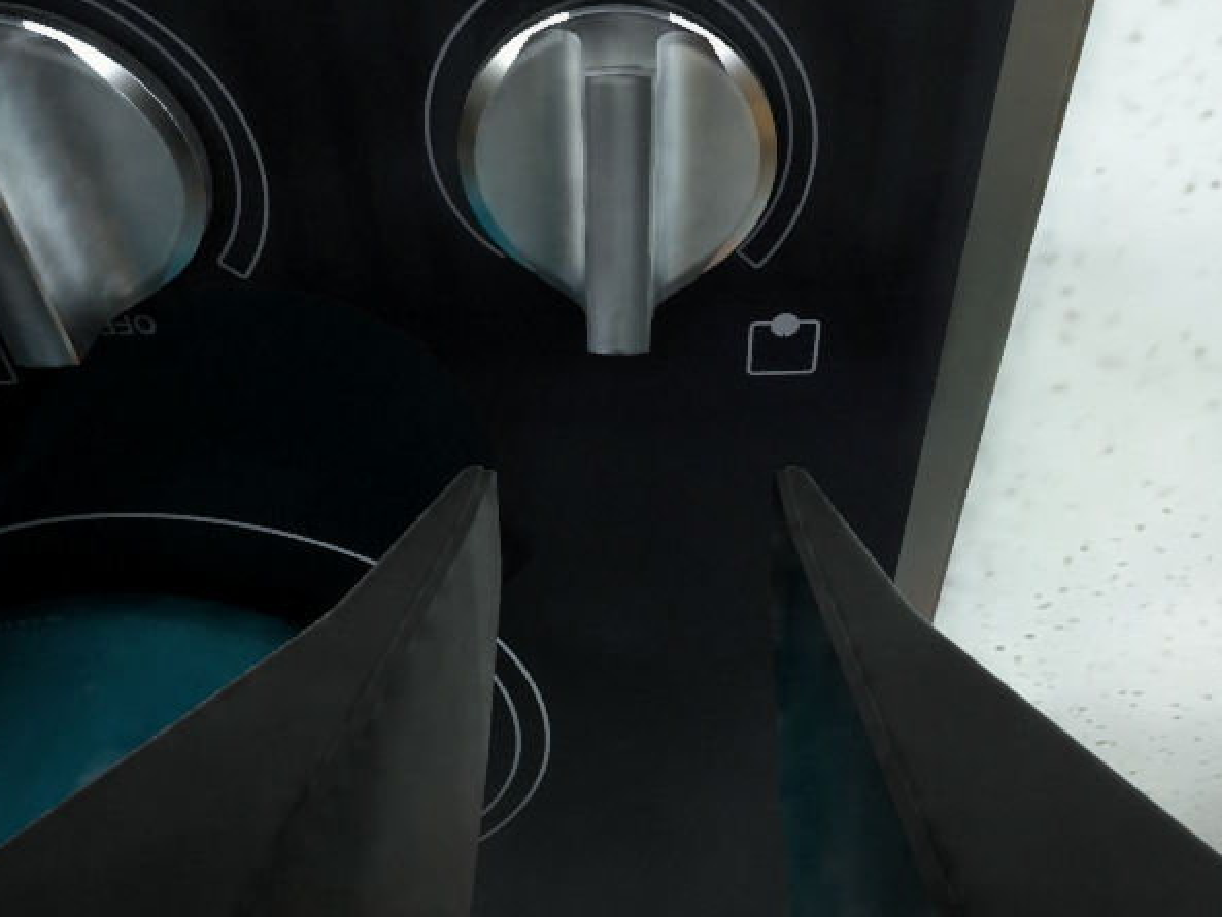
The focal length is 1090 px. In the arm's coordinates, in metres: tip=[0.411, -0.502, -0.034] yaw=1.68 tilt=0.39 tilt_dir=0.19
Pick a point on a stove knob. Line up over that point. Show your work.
Stove knob: pixel (604, 110)
Spot straight below the gripper: (631, 276)
Offset right in the picture ≈ -0.003 m
Offset up in the picture ≈ 0.021 m
Picture right, in the arm's axes = (cos(yaw), sin(yaw)) = (cos(1.68), sin(1.68)) = (-0.109, 0.994)
Picture up, in the arm's axes = (-sin(yaw), cos(yaw)) = (-0.994, -0.109)
Move = offset right * picture right + offset up * picture up = -0.003 * (-0.109, 0.994) + 0.021 * (-0.994, -0.109) = (-0.021, -0.005) m
Target = tip + move = (0.411, -0.502) + (-0.021, -0.005) = (0.390, -0.507) m
Distance to move = sqrt((-0.021)^2 + (-0.005)^2) = 0.022 m
Lined up before the move (within 0.02 m)? 0.022 >= 0.02, so no
